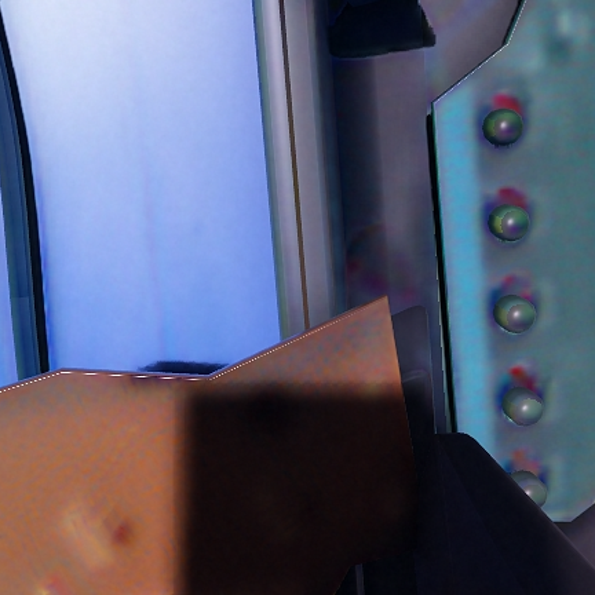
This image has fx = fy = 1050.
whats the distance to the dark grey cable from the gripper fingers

around 66 mm

